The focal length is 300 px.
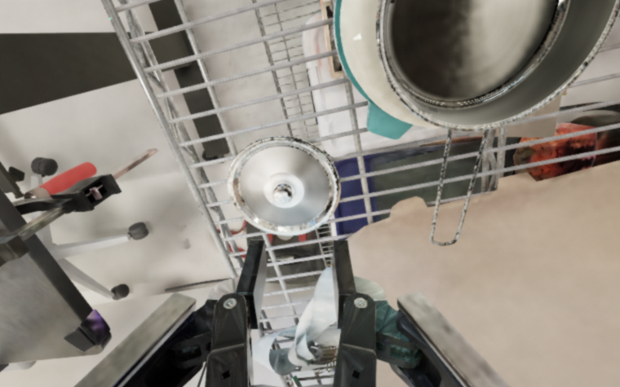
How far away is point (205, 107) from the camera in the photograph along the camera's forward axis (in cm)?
86.9

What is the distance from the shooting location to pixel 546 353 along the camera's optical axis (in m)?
0.194

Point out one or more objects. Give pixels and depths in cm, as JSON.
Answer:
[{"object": "round metal container", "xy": [538, 42], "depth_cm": 15.2}, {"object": "silver lid", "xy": [292, 184], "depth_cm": 25.9}]

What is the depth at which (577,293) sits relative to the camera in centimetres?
21.3

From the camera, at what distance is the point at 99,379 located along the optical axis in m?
0.085

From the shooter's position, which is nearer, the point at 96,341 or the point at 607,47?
the point at 607,47

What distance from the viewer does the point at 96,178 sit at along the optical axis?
31.9 centimetres

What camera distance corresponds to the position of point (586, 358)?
7.38 inches

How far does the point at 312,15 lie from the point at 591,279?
1.813 ft

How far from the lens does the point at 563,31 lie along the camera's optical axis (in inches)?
5.67

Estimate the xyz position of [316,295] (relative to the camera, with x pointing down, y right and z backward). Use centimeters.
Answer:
(9.8, 0.7, -28.7)

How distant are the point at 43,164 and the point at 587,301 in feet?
4.415

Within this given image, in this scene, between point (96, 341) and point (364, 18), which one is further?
point (96, 341)

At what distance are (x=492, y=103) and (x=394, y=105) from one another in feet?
0.165

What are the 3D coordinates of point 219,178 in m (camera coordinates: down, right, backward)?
(-0.055, -0.318, -1.058)

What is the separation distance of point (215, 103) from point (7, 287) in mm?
269

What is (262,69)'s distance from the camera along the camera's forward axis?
0.220 meters

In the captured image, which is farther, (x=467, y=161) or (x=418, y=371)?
(x=467, y=161)
